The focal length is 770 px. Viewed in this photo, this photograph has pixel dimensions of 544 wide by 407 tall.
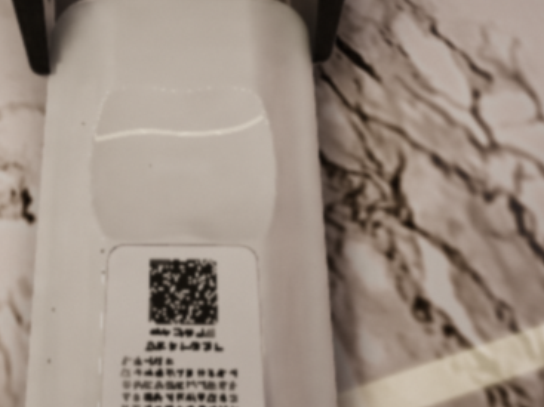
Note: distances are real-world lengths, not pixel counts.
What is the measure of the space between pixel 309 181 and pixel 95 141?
0.127ft

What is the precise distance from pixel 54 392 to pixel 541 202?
101 millimetres

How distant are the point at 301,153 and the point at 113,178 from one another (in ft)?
0.114

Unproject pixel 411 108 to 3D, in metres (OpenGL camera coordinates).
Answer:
(0.029, 0.020, -0.164)

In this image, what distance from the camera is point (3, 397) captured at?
135 mm

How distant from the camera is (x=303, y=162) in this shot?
141 mm

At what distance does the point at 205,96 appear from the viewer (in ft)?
0.441

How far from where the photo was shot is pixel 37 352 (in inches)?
4.90

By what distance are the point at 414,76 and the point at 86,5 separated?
0.231ft

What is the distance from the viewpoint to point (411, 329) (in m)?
0.150

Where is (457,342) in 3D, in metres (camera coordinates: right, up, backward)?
(0.034, -0.025, -0.150)

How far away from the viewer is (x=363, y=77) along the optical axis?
6.50 inches

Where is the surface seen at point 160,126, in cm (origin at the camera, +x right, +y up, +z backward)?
(-2.0, 1.4, -13.4)

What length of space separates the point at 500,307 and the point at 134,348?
0.074 metres

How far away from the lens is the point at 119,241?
123 millimetres

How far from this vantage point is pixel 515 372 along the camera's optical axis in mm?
150

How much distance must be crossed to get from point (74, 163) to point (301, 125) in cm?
4.2

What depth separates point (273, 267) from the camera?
126 mm
